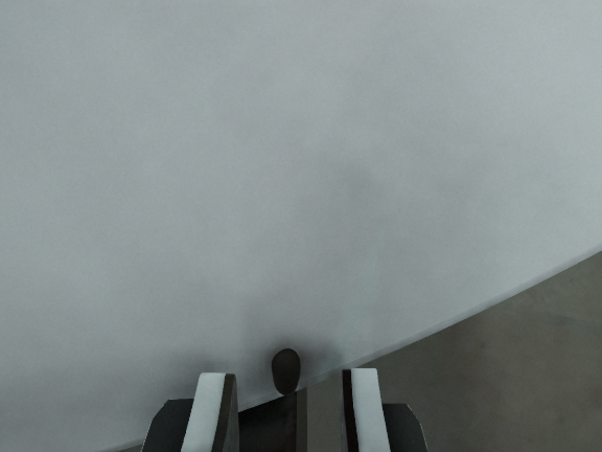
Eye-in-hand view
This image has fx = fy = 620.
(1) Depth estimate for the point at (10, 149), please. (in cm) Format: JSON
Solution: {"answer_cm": 11.1}
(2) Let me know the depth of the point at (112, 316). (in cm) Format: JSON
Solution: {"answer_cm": 12.3}
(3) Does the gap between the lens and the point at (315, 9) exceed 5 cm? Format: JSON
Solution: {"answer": true}
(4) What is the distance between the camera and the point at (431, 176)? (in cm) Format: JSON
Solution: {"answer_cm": 11.1}
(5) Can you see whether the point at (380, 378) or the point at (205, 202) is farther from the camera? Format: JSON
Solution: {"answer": "point at (380, 378)"}
